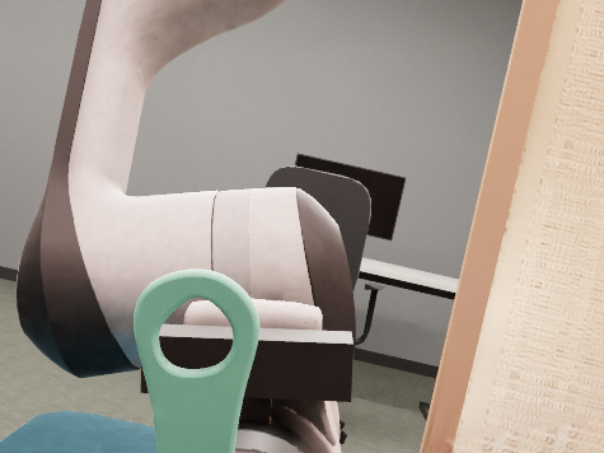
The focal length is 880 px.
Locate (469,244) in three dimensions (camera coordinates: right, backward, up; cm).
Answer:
(17.8, -93.4, -2.0)

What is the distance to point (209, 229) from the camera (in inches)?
17.89

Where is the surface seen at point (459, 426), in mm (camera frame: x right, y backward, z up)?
(168, -941, -214)

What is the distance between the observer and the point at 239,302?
0.21m

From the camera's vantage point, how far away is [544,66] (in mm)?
933

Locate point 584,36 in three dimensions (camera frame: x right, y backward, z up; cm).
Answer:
(29.9, -93.1, 20.1)

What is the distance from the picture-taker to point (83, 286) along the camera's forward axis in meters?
0.45

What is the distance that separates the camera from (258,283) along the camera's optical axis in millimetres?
445

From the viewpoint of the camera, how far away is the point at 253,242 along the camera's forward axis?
449 mm

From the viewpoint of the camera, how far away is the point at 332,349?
0.37m

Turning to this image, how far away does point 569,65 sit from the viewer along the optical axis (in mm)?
933

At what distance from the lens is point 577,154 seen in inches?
36.80
